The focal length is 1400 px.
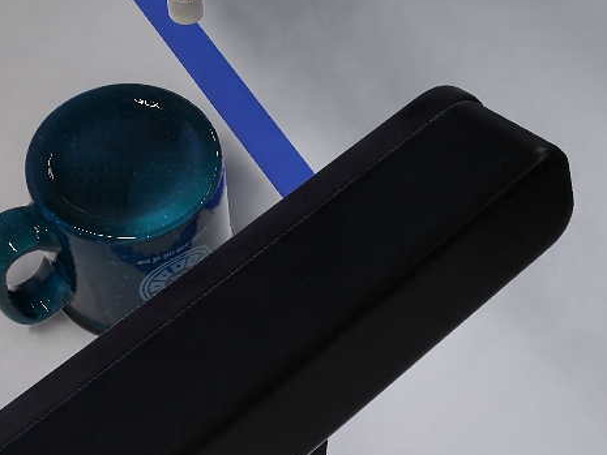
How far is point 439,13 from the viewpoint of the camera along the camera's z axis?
85.0 cm

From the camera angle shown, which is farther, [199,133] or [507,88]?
[507,88]

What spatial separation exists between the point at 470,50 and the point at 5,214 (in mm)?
310

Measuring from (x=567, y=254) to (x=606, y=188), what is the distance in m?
0.05

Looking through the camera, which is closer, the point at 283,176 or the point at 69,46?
the point at 283,176

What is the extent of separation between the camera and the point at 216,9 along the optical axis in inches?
33.53

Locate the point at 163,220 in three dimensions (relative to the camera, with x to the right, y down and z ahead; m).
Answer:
(-0.065, -0.003, 0.656)

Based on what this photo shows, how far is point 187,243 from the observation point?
0.67m

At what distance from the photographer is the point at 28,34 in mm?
841

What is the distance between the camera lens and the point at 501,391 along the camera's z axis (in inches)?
27.94

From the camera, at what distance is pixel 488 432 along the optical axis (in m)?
0.70

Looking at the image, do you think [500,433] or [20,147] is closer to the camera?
[500,433]

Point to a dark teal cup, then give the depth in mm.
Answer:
(90,164), 677 mm

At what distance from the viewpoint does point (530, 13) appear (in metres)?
0.85

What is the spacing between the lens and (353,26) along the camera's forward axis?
2.770 ft

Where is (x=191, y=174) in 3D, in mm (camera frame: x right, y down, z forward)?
(-54, -26, 673)

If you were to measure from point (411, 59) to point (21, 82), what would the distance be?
0.753ft
